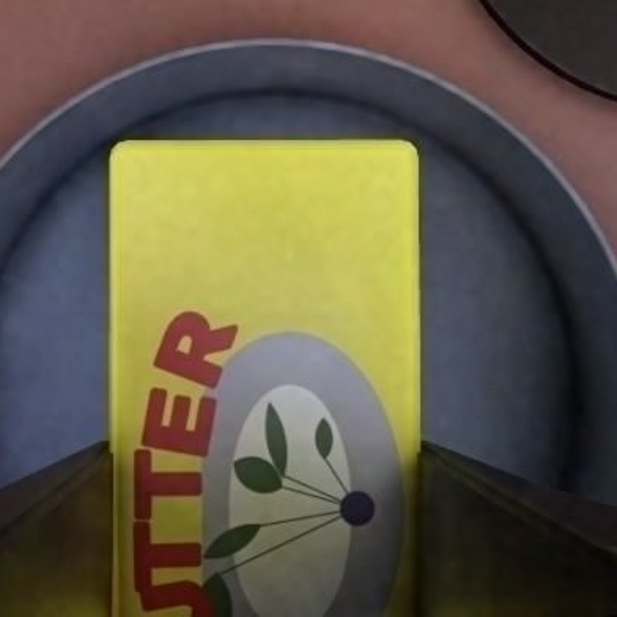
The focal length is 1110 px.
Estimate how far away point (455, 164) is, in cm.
21.0
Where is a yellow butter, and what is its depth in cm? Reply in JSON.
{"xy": [254, 501], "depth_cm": 12.1}
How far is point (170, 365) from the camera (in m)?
0.12
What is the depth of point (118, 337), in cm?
12.2
